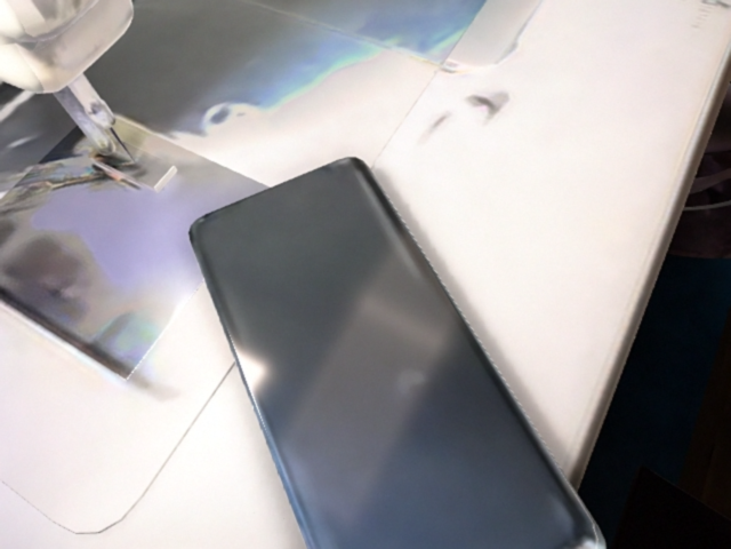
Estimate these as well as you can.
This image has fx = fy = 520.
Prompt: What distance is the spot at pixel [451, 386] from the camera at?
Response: 16 cm

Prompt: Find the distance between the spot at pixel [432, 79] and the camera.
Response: 24 cm

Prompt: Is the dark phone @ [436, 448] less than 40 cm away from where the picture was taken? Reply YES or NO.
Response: YES

